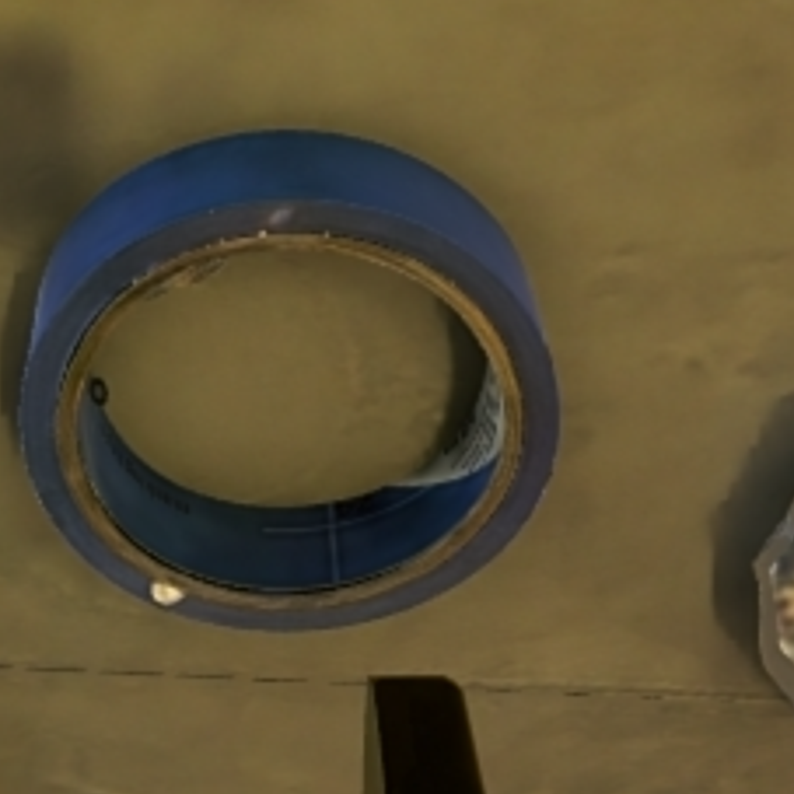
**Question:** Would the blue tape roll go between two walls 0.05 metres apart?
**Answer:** no

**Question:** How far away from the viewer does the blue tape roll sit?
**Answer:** 0.329 metres from the camera.

